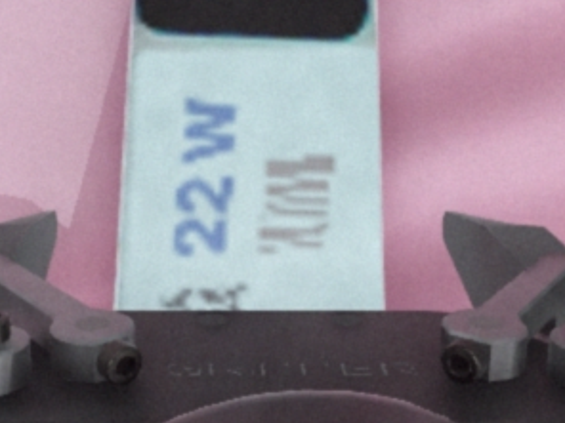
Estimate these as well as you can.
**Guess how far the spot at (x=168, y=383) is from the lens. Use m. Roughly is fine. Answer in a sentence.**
The spot at (x=168, y=383) sits about 0.12 m away.

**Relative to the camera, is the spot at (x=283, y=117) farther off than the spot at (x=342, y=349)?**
Yes.

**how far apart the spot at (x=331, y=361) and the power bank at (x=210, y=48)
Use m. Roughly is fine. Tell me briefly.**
Straight line: 0.14 m.

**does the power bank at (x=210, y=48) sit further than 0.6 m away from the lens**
No.

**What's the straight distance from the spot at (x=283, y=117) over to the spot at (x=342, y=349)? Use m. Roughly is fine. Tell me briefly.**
0.12 m or so.

